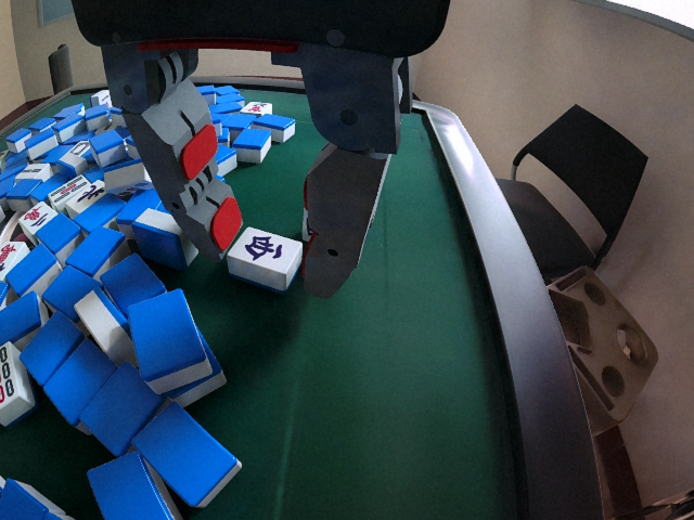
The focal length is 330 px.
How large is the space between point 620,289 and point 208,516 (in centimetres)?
129.8

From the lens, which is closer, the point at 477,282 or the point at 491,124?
the point at 477,282

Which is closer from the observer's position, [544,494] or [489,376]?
[544,494]

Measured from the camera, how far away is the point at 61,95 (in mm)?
476

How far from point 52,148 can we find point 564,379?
1.990 feet

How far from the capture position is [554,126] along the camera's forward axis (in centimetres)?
94.8

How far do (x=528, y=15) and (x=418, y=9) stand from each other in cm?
194.8

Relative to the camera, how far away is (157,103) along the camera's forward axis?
0.124m

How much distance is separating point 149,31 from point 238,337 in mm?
173

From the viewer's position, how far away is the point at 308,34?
0.074 metres

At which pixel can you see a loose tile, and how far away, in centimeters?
(84, 368), 13.5 centimeters

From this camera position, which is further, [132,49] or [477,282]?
[477,282]

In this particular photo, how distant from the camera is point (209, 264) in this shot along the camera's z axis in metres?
0.232

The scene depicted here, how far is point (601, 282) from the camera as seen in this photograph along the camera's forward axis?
0.750 m

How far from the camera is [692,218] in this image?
0.578 m

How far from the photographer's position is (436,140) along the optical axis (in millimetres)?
450

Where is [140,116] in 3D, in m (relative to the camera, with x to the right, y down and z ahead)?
(-0.094, -0.065, 0.118)

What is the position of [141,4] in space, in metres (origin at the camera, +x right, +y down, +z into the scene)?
(-0.069, -0.086, 0.070)
